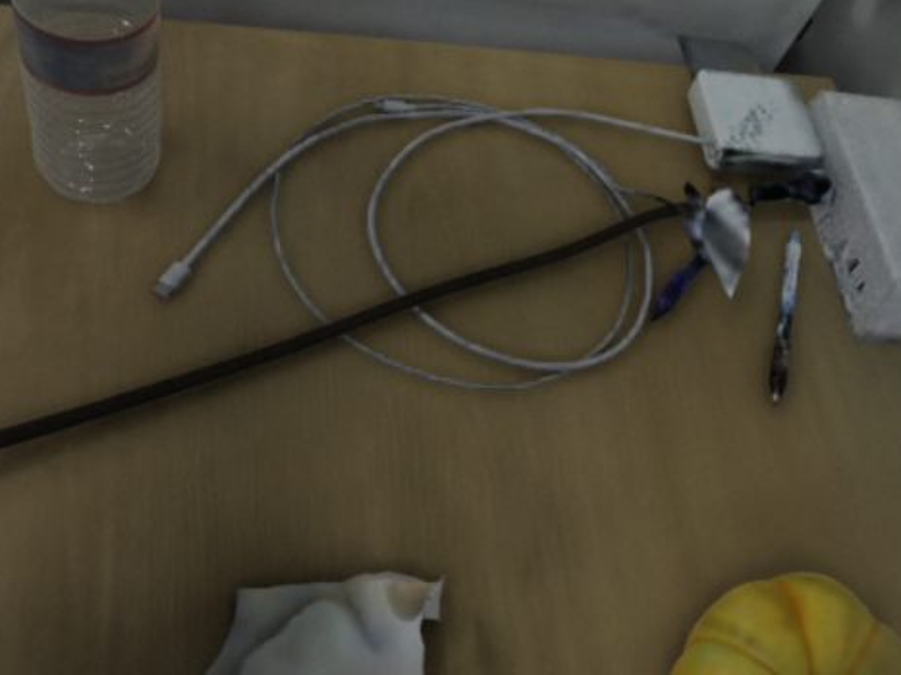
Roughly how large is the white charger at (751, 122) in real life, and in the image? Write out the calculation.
True size ~ 8.6 cm
Edges: (694, 118), (812, 127)
Size in pixels = sqrt((812 - 694)**2 + (127 - 118)**2) = 118 px
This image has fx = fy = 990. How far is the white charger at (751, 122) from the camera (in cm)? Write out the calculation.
Depth = focal length * true size / size in pixels = 990 * 8.6 / 118 = 72.2 cm
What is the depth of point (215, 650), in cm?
43.7
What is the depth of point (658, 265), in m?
0.647
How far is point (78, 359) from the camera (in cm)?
49.3
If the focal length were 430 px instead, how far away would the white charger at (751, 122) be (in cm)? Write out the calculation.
Depth = focal length * true size / size in pixels = 430 * 8.6 / 118 = 31.3 cm
